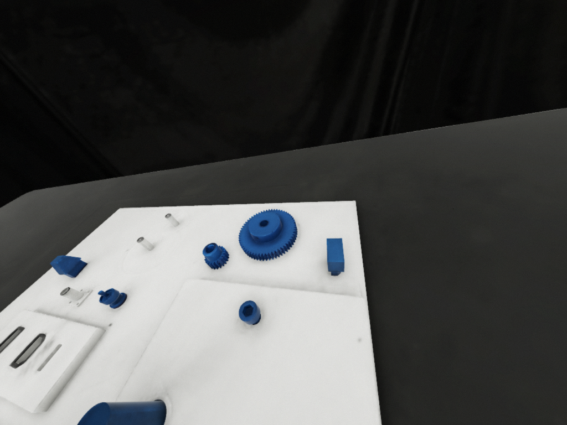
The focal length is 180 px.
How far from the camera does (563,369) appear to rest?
0.10m

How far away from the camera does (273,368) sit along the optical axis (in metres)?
0.10

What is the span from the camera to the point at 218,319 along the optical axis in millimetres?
132

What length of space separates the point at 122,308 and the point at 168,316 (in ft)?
0.23

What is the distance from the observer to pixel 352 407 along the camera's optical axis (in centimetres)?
8.9

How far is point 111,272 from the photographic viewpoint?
0.21 meters

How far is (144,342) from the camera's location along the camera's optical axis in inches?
5.71

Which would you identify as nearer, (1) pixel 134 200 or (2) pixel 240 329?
(2) pixel 240 329

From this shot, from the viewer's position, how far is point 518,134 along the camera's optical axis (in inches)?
9.20

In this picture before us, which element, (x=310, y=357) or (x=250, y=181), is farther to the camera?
(x=250, y=181)

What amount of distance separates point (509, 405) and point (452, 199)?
15.7cm

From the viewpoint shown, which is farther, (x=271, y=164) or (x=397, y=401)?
(x=271, y=164)

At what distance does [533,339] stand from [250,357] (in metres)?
0.17

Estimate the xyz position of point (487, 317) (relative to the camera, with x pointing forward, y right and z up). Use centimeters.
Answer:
(11.6, 13.1, -6.8)

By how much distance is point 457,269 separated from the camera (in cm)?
13.9

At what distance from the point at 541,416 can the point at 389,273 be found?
8.6 cm

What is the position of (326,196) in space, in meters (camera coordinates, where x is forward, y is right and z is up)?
(0.230, 0.056, 0.021)

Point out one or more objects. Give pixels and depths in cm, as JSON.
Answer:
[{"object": "small blue gear", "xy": [219, 257], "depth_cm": 17.7}, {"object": "blue stepped cylinder", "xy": [116, 302], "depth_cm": 17.1}, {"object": "large blue gear", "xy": [274, 229], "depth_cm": 17.3}, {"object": "small blue fastener", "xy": [251, 313], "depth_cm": 12.0}]
